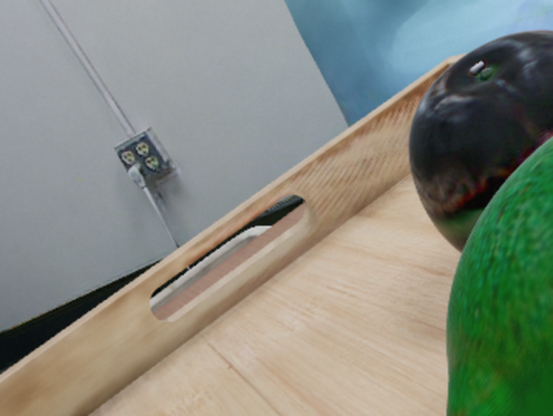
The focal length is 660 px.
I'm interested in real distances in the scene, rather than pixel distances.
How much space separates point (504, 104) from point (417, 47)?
65.5cm

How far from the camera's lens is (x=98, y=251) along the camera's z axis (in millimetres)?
1924

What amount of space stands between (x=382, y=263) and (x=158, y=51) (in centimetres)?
149.4

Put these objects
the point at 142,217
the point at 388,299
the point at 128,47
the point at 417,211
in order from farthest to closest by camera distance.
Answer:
1. the point at 142,217
2. the point at 128,47
3. the point at 417,211
4. the point at 388,299

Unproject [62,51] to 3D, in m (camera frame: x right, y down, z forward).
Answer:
(-0.536, -0.388, 1.693)

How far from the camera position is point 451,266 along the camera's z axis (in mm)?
215

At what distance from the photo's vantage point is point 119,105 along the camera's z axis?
1.724 m

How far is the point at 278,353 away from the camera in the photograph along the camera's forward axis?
0.736 ft

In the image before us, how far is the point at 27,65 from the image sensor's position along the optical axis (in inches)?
67.95

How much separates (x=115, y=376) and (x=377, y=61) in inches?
25.46

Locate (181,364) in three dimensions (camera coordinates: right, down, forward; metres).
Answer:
(-0.038, 0.062, 0.258)

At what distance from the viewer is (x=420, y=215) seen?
26.3 cm

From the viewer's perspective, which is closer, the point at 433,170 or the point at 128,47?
the point at 433,170

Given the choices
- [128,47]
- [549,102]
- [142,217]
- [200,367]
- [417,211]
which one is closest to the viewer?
[549,102]

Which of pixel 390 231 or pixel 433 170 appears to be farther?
pixel 390 231

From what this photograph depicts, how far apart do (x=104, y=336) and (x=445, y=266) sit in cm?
13.7

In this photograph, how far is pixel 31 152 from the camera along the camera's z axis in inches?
71.99

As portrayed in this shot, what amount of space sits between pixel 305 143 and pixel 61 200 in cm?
72.5

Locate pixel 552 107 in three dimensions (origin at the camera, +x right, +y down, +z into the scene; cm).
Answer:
(6.5, -2.4, 15.8)

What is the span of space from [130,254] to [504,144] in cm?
181.7

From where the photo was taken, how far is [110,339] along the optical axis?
0.263 m

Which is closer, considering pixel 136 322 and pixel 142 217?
pixel 136 322

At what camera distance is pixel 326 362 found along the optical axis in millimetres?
203
